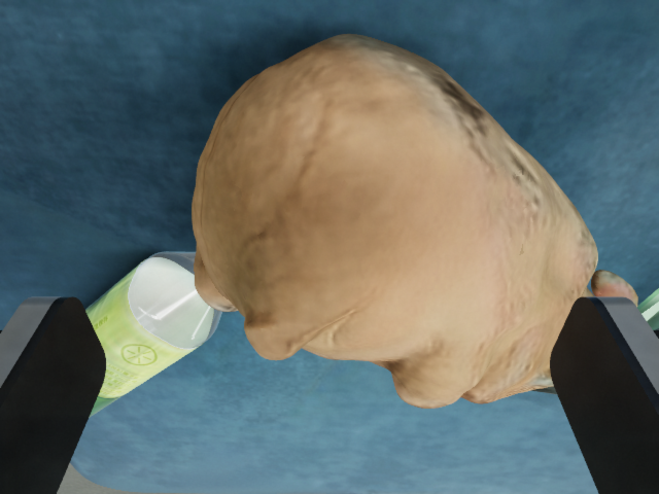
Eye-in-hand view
> depth of the spot at pixel (43,482)
~7.2 cm
> i need the depth for the brown animal toy at pixel (289,225)
~14.8 cm
> How far is the spot at pixel (123,15) from where the picture was taken?
~22.0 cm
> Depth-wise, how much farther is the spot at pixel (551,135) than the spot at pixel (622,491)?
~18.8 cm
> distance from camera to the spot at pixel (244,62)?
~23.4 cm
